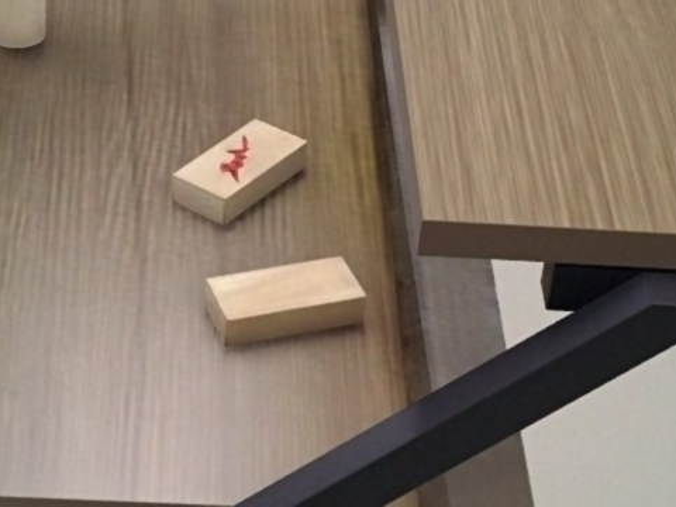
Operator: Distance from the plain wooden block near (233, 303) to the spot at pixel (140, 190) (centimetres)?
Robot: 10.8 cm
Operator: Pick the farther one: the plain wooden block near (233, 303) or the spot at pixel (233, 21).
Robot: the spot at pixel (233, 21)
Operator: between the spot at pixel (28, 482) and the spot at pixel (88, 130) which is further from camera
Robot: the spot at pixel (88, 130)
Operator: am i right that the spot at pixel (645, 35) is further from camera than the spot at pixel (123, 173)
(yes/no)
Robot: no
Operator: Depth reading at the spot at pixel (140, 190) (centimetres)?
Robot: 95.0 cm
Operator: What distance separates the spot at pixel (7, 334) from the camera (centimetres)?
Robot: 85.8 cm
